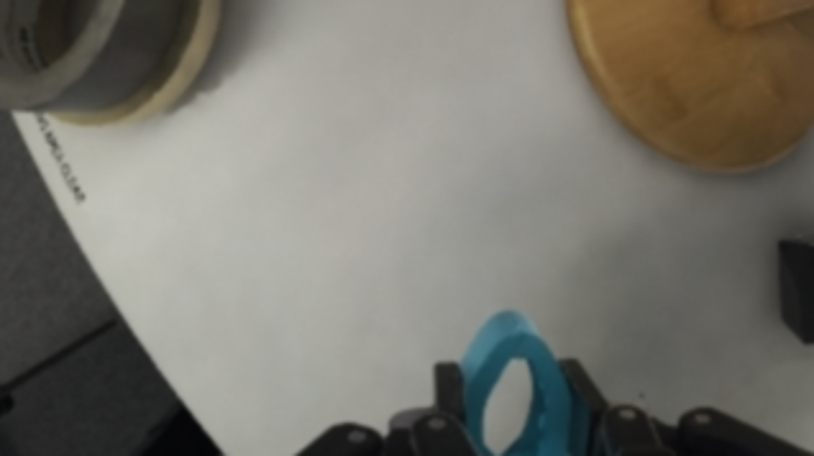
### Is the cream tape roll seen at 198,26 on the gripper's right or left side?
left

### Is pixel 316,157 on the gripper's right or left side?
left

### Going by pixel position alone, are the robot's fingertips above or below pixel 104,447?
above

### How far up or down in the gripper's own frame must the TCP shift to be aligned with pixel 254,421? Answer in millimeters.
66 down

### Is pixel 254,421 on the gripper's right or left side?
left

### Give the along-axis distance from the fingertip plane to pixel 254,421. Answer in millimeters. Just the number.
94

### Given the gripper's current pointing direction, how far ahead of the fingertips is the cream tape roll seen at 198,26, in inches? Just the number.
2.7

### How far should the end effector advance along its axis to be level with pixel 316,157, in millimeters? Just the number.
93

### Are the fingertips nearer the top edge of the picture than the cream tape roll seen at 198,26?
no

